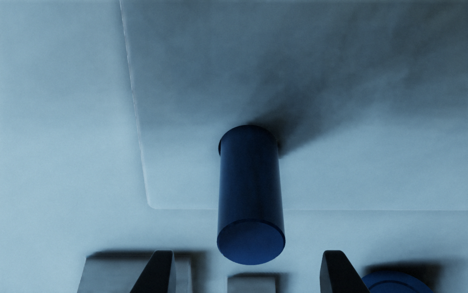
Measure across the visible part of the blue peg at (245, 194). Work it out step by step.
Real size ≈ 1.5 cm
Edge pixels: (219, 194), (281, 194)
Apparent size = 281 - 219 = 62 px
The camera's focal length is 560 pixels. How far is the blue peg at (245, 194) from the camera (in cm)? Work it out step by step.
Distance = focal length × real size / apparent size = 560 × 1.5 / 62 = 13.5 cm
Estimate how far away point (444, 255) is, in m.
0.206
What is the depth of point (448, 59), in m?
0.139
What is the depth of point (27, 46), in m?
0.153
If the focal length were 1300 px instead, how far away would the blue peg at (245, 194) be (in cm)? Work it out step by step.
Distance = focal length × real size / apparent size = 1300 × 1.5 / 62 = 31.5 cm
